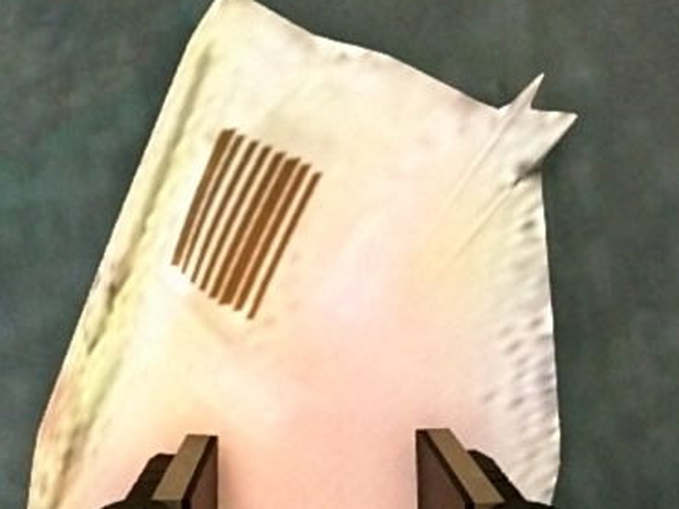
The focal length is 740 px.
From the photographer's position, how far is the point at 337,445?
14.7cm

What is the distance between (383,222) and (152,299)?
5.1 centimetres

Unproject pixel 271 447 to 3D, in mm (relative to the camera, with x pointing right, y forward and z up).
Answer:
(-14, 145, -39)

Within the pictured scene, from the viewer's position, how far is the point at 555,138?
0.171m

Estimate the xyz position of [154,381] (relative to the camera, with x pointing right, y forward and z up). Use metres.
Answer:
(-0.038, 0.149, -0.026)

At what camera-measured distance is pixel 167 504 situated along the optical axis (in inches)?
4.61

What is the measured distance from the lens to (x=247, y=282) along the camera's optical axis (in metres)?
0.152

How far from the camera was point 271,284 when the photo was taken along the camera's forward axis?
153mm

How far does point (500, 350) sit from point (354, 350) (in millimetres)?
34

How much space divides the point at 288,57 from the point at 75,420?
9.2 centimetres

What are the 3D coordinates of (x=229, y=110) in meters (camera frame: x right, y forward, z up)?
(-0.024, 0.164, 0.031)

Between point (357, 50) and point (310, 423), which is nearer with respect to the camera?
point (310, 423)

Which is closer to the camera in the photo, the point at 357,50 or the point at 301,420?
the point at 301,420

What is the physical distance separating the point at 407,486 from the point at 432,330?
0.108ft

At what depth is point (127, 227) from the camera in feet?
0.537

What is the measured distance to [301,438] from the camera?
14.6cm

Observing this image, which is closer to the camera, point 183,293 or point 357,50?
point 183,293

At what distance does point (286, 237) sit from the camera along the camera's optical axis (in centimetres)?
15.6

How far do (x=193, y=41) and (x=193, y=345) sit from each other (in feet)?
0.231

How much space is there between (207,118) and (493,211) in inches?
2.56

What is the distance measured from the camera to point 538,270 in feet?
0.551
